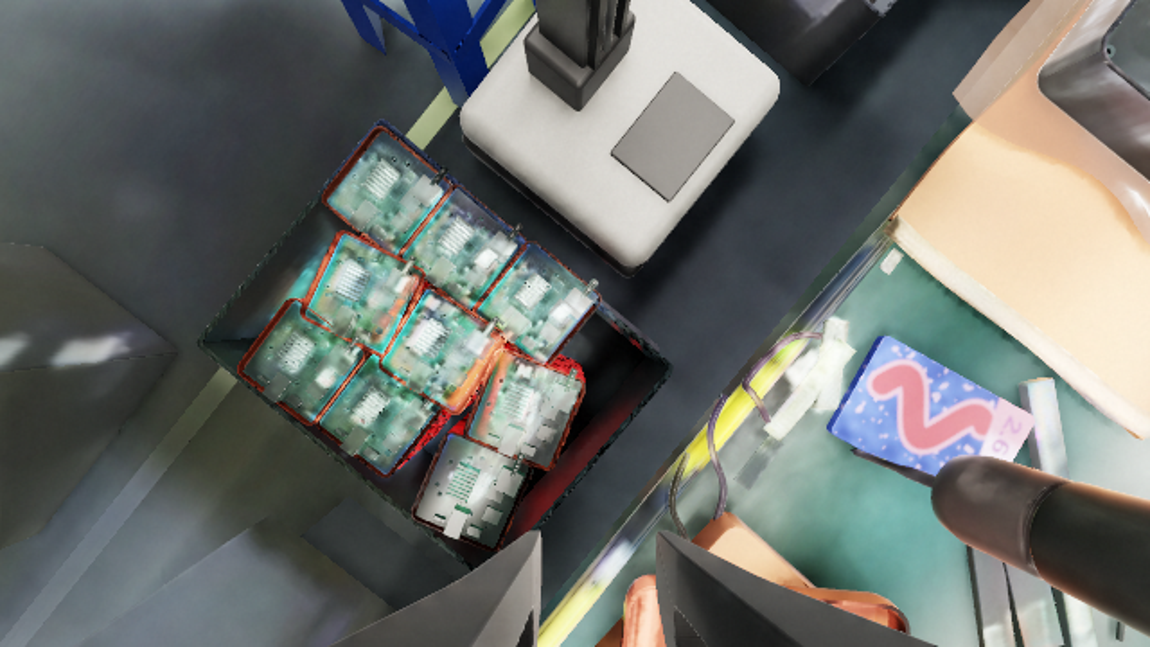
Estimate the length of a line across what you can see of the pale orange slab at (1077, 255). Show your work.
Physical size ≈ 8.5 cm
Opposite edges: (1012, 336), (1121, 201)
Size in pixels = √((1121 - 1012)² + (336 - 201)²) = 174 px
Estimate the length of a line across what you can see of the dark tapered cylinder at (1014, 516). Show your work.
Physical size ≈ 3.2 cm
Opposite edges: (994, 557), (1038, 469)
Size in pixels = √((1038 - 994)² + (557 - 469)²) = 98 px
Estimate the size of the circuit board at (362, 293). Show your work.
Physical size ≈ 12.0 cm
Opposite edges: (342, 337), (382, 253)
Size in pixels = √((382 - 342)² + (337 - 253)²) = 93 px
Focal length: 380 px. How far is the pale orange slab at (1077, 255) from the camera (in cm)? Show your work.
Distance = focal length × physical size / size in pixels = 380 × 8.5 / 174 = 18.6 cm
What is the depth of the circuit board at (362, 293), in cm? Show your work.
Distance = focal length × physical size / size in pixels = 380 × 12.0 / 93 = 49.0 cm
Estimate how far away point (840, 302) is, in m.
0.190
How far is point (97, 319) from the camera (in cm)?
84.5
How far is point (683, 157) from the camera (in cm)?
71.8
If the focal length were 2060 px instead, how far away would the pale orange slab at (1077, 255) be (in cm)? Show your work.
Distance = focal length × physical size / size in pixels = 2060 × 8.5 / 174 = 100.6 cm
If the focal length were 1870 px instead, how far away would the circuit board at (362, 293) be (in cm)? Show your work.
Distance = focal length × physical size / size in pixels = 1870 × 12.0 / 93 = 241.3 cm
